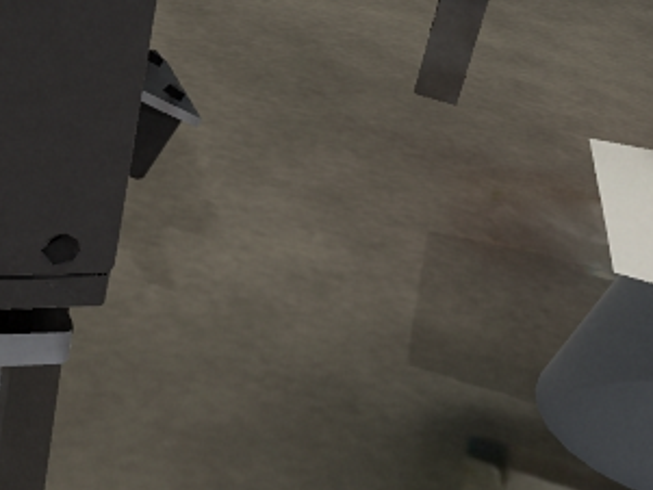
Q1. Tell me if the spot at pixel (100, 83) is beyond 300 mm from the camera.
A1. nope

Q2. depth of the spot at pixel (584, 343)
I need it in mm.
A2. Approximately 1191 mm.

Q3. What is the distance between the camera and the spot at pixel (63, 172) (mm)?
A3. The camera is 196 mm from the spot at pixel (63, 172).

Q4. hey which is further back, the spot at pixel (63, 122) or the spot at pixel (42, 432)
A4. the spot at pixel (42, 432)

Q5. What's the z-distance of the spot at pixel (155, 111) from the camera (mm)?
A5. I'd estimate 273 mm.

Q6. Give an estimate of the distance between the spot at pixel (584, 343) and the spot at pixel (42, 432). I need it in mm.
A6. Estimated: 569 mm.

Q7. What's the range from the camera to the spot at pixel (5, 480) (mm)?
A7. I'd estimate 717 mm.

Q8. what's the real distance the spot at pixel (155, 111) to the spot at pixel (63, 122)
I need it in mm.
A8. Roughly 82 mm in a straight line.

